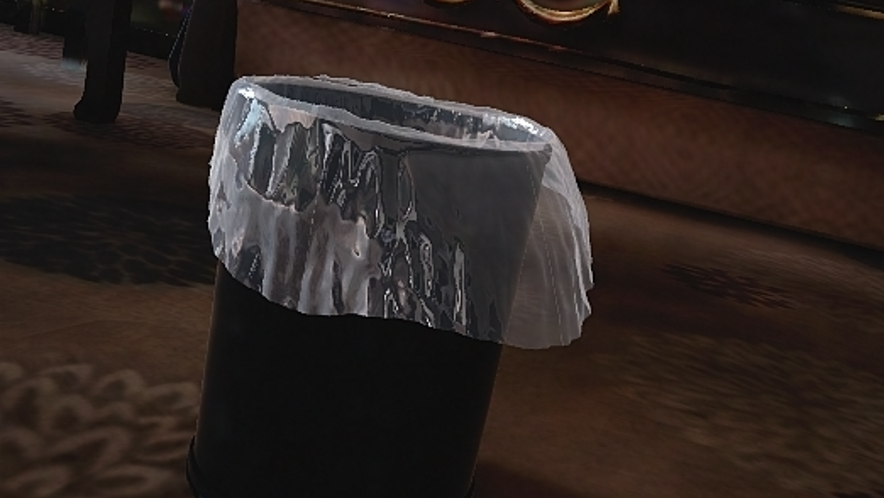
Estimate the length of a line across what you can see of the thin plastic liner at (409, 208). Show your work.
Real span ≈ 23.7 cm
Edge pixels: (210, 177), (589, 237)
Span in the image = √((589 - 210)² + (237 - 177)²) = 384 px
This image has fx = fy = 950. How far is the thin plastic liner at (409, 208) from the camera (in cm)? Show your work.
Depth = focal length × real span / span in the image = 950 × 23.7 / 384 = 58.6 cm
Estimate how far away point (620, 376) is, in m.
1.006
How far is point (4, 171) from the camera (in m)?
1.310
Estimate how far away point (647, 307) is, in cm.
130.7
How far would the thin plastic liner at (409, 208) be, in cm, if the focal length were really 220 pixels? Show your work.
Depth = focal length × real span / span in the image = 220 × 23.7 / 384 = 13.6 cm
